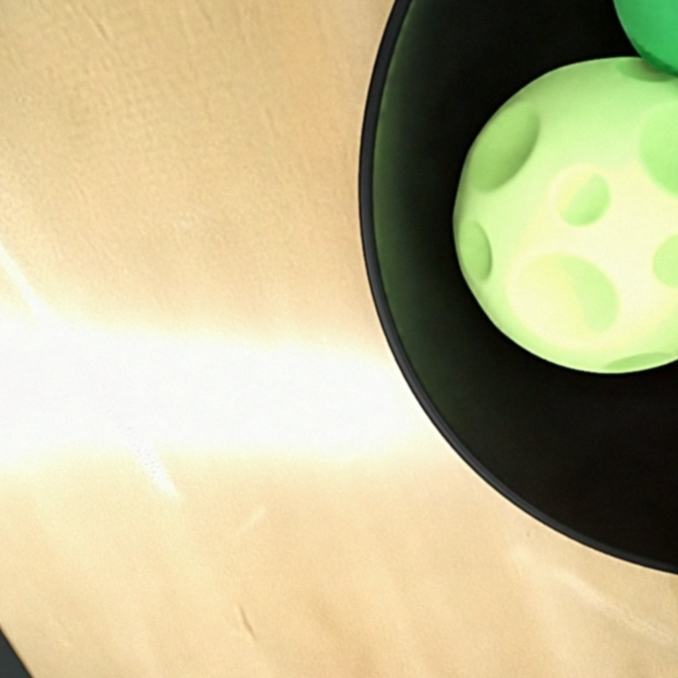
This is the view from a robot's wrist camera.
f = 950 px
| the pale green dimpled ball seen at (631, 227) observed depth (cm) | 16.7 |
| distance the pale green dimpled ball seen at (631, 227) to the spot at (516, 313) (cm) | 2.9 |
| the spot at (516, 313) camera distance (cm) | 18.6 |
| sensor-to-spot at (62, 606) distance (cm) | 29.2 |
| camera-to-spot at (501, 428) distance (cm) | 20.5 |
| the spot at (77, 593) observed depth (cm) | 29.0 |
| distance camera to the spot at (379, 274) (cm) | 17.3 |
